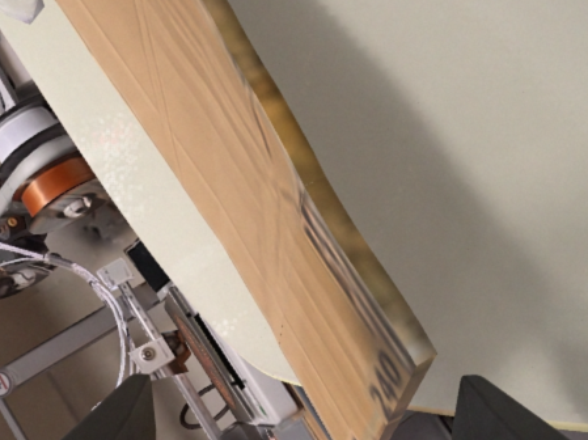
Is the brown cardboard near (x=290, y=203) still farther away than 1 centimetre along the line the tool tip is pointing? yep
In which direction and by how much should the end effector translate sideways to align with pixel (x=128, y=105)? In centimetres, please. 5 centimetres to the left
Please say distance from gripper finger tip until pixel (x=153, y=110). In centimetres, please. about 12 centimetres
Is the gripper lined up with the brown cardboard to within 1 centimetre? nope
